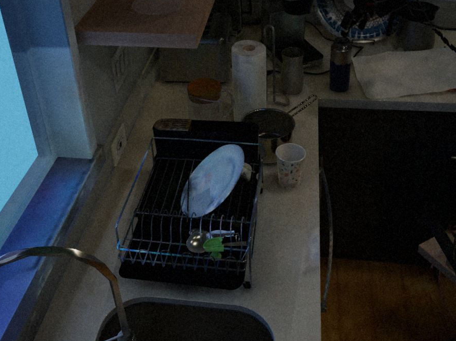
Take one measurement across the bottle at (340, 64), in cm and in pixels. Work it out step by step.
Real size ~ 7.3 cm
Edges: (330, 64), (350, 65)
Apparent size = sqrt((350 - 330)**2 + (65 - 64)**2) = 20 px
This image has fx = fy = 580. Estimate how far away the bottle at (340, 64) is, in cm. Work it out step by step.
Distance from the camera = focal length * real size / apparent size = 580 * 7.3 / 20 = 211.7 cm
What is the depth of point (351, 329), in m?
2.308
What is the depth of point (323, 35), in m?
2.464
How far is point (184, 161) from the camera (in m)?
1.709
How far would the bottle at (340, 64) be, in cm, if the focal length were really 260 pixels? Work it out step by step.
Distance from the camera = focal length * real size / apparent size = 260 * 7.3 / 20 = 94.9 cm
